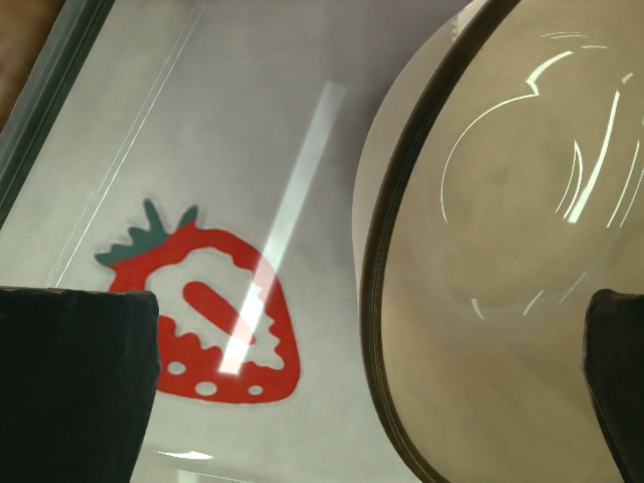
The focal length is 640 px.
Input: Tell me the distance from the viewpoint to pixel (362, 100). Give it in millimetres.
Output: 160 millimeters, roughly.
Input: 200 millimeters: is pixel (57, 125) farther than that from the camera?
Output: No.
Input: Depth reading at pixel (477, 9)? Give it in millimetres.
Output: Roughly 95 millimeters from the viewpoint.
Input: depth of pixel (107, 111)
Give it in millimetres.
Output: Close to 134 millimeters.
